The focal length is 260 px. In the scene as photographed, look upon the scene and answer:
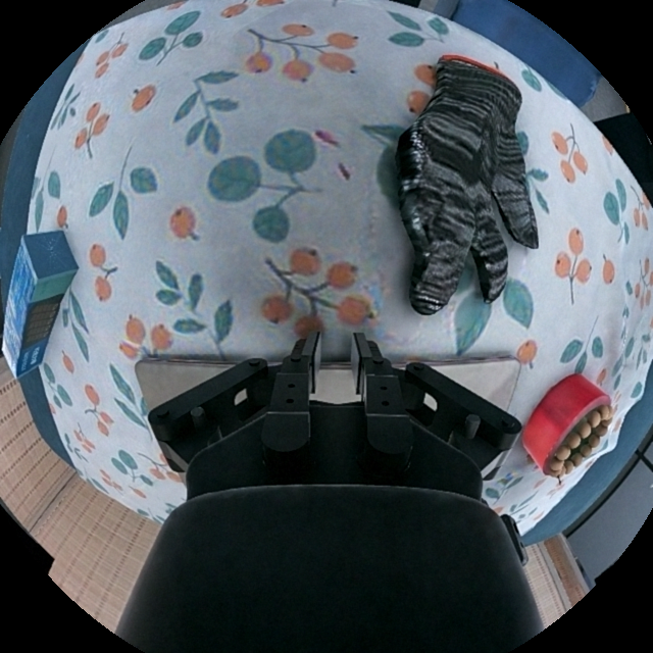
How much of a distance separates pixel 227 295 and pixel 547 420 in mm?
288

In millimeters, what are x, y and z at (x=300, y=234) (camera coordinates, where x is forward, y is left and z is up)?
(145, 15, 55)

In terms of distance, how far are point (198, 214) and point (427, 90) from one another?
17.1cm

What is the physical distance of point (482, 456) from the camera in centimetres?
6.5

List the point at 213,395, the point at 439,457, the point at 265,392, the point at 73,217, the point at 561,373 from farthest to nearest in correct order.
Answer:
the point at 561,373, the point at 73,217, the point at 265,392, the point at 213,395, the point at 439,457

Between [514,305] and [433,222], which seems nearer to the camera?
[433,222]

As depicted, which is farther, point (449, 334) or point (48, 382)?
point (48, 382)

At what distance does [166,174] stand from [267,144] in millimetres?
74

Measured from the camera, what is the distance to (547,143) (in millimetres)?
107

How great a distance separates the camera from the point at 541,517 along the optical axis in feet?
0.91

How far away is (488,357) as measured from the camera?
0.526 feet

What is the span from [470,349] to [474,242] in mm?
78

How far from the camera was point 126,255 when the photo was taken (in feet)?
0.49

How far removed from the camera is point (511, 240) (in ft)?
0.45

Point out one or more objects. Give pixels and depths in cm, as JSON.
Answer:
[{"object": "blue cookie box", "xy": [52, 252], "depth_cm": 12.3}, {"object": "wooden bead bracelet", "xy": [603, 414], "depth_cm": 12.4}]

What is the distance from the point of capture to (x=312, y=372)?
0.13 meters

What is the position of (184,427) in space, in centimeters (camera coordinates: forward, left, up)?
(7.4, 4.8, -3.4)

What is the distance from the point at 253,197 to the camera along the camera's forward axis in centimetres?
13.8
